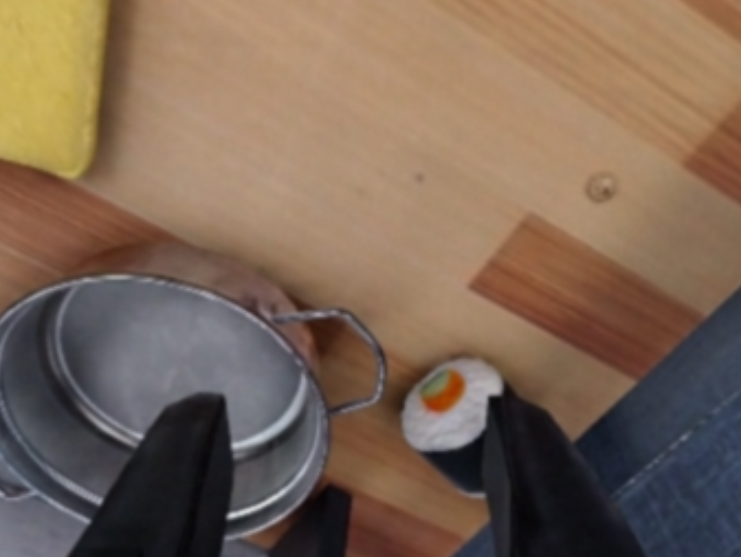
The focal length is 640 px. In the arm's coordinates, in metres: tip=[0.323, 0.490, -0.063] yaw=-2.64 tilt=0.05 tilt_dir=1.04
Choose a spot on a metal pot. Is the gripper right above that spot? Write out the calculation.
Metal pot: pixel (128, 311)
Spot straight below the gripper: (362, 333)
Gap right in the picture: about -0.072 m
Gap up in the picture: about -0.013 m (measured parallel to the ground, though from here the point appears above the landing spot)
Picture right, in the arm's axes = (cos(yaw), sin(yaw)) = (cos(-2.64), sin(-2.64)) = (-0.877, -0.481)
Picture up, in the arm's axes = (-sin(yaw), cos(yaw)) = (0.481, -0.877)
Move = gap right * picture right + gap up * picture up = -0.072 * (-0.877, -0.481) + (-0.013) * (0.481, -0.877) = (0.057, 0.046) m
Target = tip + move = (0.323, 0.490) + (0.057, 0.046) = (0.380, 0.536) m
Length of the move = sqrt(0.057^2 + 0.046^2) = 0.073 m
Lined up (within 0.02 m)? 0.073 >= 0.02, so no
